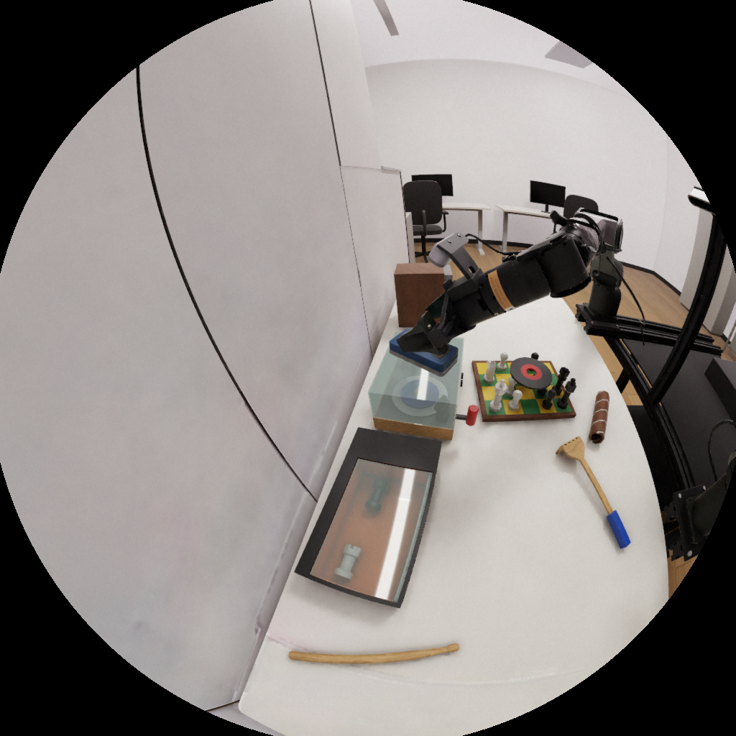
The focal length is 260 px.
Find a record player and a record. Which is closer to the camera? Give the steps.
Record player: at (417, 395), depth ≈ 37.5 cm
Record: at (523, 364), depth ≈ 44.1 cm
Depths: 37.5 < 44.1
Closer to the camera: record player
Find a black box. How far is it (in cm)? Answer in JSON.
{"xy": [383, 465], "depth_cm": 34.5}
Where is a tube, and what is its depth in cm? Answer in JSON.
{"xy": [599, 427], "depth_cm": 32.4}
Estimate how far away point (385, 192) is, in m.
0.749
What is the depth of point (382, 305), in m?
0.780
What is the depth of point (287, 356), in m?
0.310
